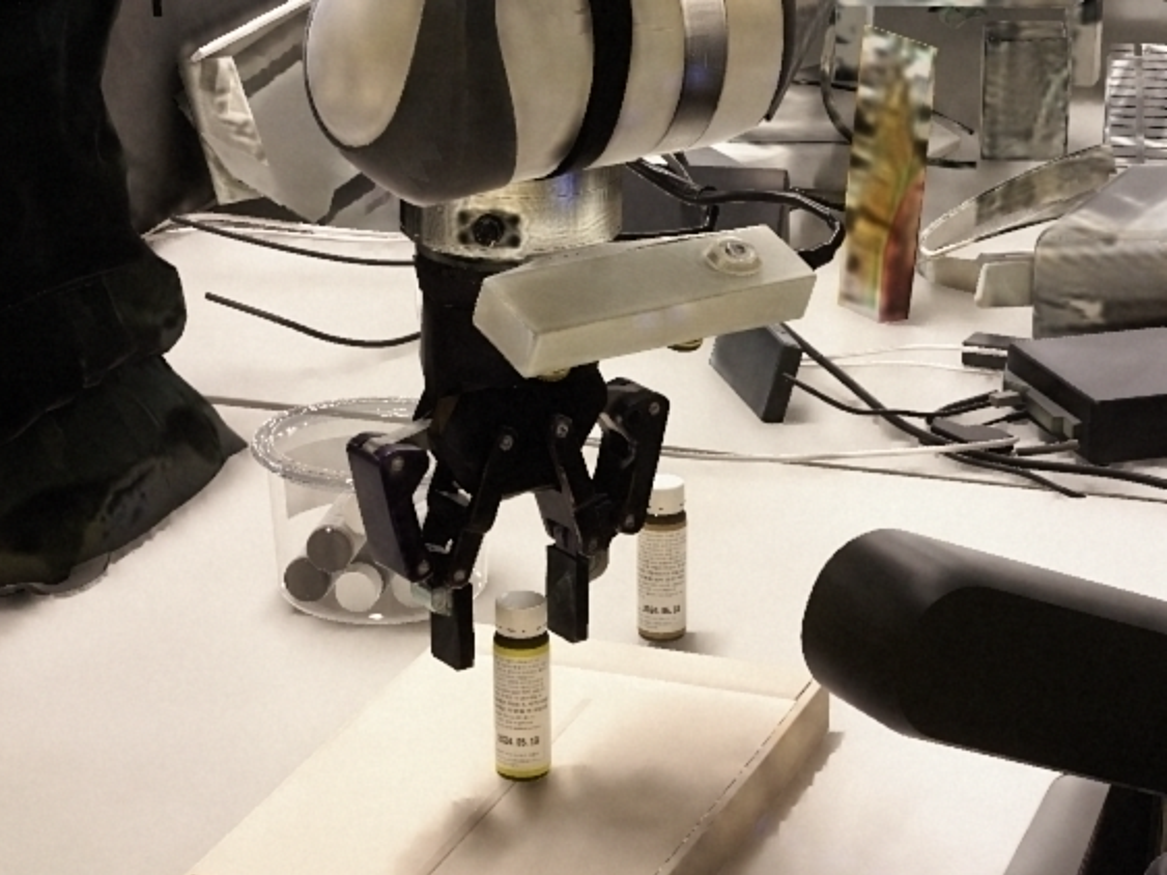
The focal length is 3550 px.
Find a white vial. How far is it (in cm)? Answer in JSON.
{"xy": [666, 542], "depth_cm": 165.2}
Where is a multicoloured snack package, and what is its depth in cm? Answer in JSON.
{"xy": [881, 264], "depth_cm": 213.0}
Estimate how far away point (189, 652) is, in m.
1.67
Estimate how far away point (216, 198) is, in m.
2.43
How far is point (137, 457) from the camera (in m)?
1.82
